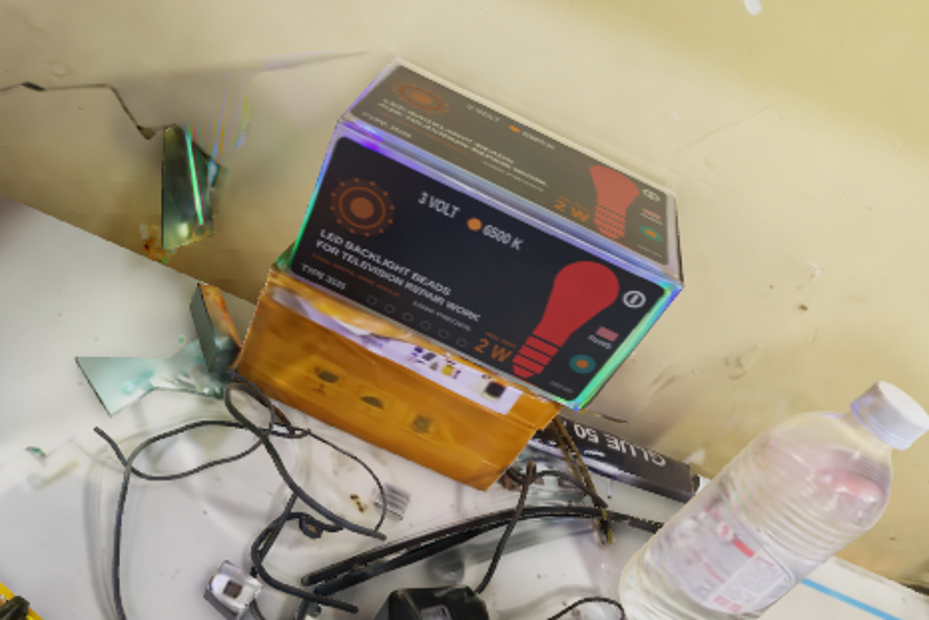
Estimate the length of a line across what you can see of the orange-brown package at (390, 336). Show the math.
Physical size ≈ 17.7 cm
Edges: (271, 263), (539, 428)
Apparent size = √((539 − 271)² + (428 − 263)²) = 315 px
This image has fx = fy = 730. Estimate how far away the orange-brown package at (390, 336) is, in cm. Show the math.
Depth = focal length × physical size / apparent size = 730 × 17.7 / 315 = 41.0 cm
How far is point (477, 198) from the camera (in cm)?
34.6
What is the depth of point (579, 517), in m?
0.469
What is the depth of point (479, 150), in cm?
37.0
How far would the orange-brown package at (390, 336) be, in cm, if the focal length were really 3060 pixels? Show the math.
Depth = focal length × physical size / apparent size = 3060 × 17.7 / 315 = 171.9 cm
